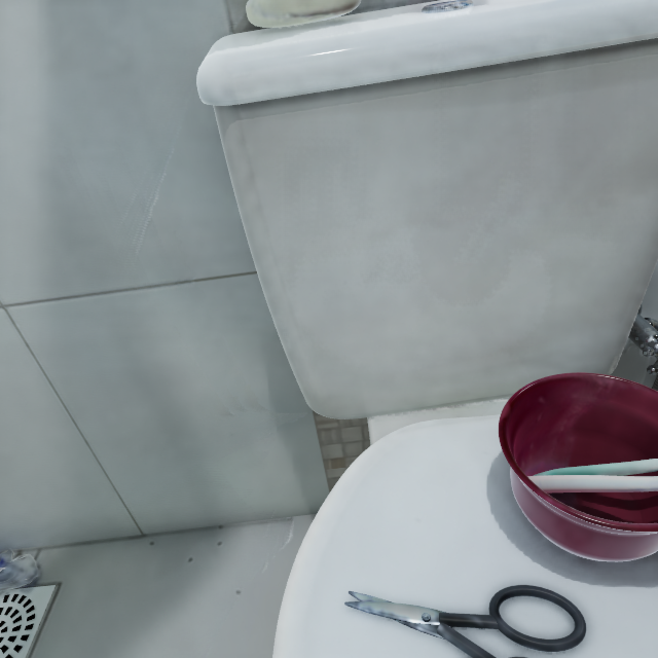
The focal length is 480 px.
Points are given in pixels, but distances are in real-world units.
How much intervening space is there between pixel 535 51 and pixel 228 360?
488 millimetres

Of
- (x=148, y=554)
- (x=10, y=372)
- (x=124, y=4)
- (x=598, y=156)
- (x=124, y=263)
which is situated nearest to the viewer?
(x=598, y=156)

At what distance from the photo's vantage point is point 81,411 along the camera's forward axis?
0.696 m

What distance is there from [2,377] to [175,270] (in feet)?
1.014

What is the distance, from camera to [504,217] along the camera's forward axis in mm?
387

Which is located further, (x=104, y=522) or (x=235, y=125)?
(x=104, y=522)

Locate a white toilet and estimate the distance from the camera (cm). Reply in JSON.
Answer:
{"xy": [413, 299], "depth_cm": 42.9}

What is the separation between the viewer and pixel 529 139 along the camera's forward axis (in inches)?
13.86

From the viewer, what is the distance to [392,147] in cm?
34.9

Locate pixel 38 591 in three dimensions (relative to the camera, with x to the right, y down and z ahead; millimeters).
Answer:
(-497, 450, 816)

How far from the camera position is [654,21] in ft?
1.021

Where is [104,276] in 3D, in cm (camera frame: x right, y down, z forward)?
(-26.8, -6.3, 56.9)

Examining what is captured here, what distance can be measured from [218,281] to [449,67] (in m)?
0.357

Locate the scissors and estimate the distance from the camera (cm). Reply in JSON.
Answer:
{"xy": [366, 604], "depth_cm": 33.5}

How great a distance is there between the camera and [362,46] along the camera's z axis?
1.024 ft

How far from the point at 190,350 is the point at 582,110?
50.6 centimetres

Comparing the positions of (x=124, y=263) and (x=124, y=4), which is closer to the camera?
(x=124, y=4)

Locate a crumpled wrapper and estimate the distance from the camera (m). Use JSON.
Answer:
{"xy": [10, 571], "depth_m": 0.847}

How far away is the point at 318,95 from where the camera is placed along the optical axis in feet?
1.073

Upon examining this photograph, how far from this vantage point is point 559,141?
1.163ft
